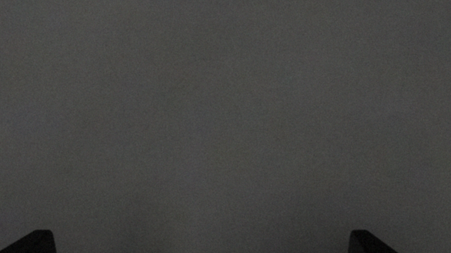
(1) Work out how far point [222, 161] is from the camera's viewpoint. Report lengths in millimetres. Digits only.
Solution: 179
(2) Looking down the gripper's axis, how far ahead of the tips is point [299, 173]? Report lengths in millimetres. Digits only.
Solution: 62
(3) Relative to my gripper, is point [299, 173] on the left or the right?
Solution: right
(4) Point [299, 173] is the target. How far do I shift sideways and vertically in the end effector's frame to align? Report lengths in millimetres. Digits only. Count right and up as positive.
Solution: 37, -12
